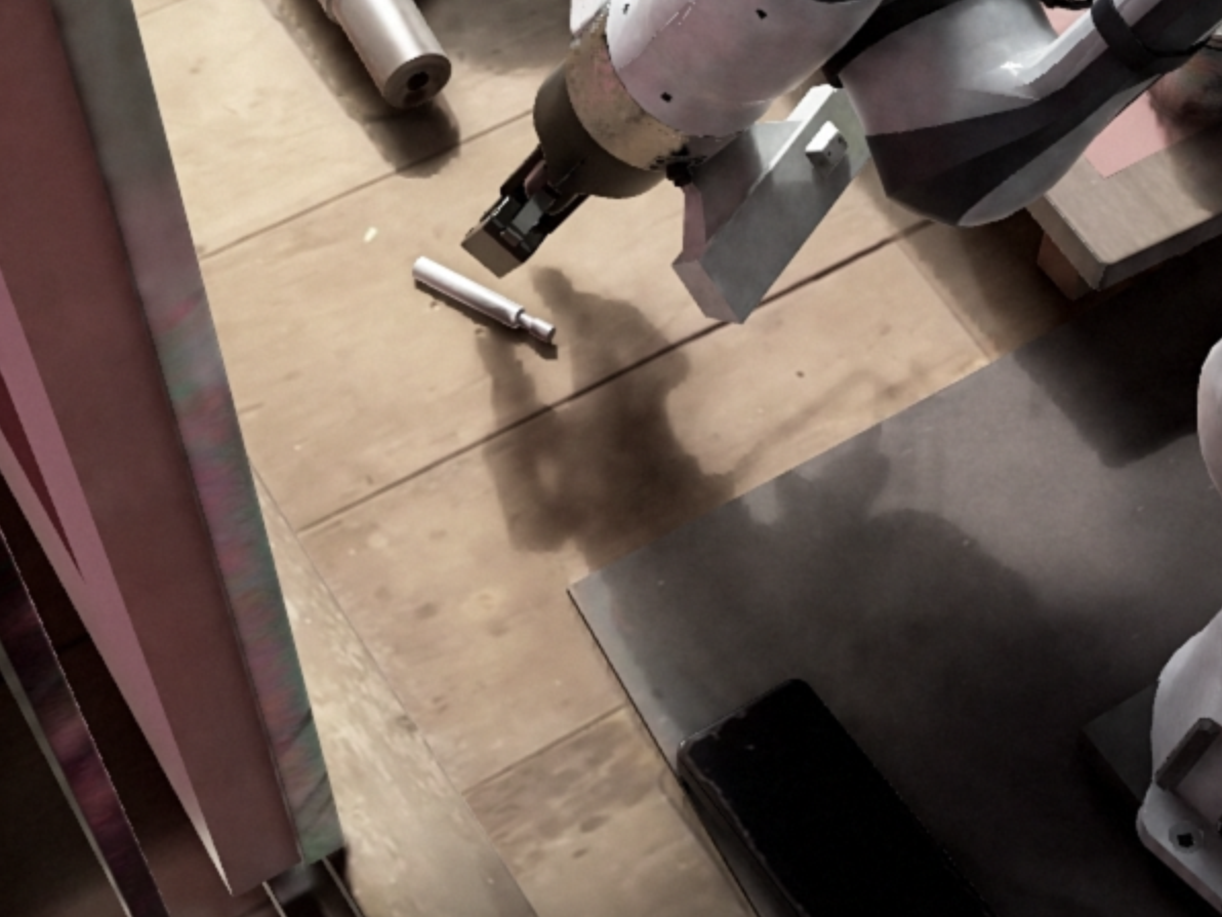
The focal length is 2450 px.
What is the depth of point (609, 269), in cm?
133.2
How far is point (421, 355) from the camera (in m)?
1.29
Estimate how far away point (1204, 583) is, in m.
1.23
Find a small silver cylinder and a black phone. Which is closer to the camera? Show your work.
Small silver cylinder: pixel (445, 282), depth ~ 131.0 cm
Black phone: pixel (825, 809), depth ~ 113.4 cm
Comparison: 113.4 < 131.0
Answer: black phone
